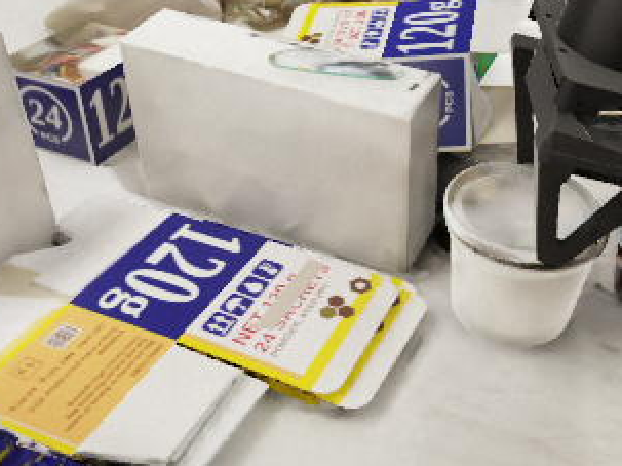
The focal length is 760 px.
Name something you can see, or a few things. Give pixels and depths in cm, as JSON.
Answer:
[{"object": "white box", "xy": [354, 150], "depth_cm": 44.9}, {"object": "translucent lid", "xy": [503, 226], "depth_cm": 39.4}]

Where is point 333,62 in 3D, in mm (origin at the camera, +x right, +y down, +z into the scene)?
(14, -102, 454)

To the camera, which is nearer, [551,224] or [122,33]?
[551,224]

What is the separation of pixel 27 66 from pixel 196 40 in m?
0.173

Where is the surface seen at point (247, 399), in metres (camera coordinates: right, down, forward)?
(-0.031, 0.084, 0.399)

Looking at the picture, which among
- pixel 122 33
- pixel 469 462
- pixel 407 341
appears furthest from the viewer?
pixel 122 33

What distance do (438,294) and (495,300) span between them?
69 millimetres

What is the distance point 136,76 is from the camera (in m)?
0.508

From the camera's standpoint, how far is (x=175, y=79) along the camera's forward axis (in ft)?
1.611

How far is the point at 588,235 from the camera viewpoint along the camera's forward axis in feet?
1.145

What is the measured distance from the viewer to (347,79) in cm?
45.2

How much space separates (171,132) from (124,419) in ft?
0.675

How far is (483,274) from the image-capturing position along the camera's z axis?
40.2 cm

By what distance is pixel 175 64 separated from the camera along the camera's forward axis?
0.484 m

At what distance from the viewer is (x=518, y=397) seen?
40.8 centimetres

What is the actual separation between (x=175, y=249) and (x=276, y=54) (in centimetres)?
13.5

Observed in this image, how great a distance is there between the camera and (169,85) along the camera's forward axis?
49.7 centimetres

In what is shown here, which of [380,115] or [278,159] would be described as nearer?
[380,115]
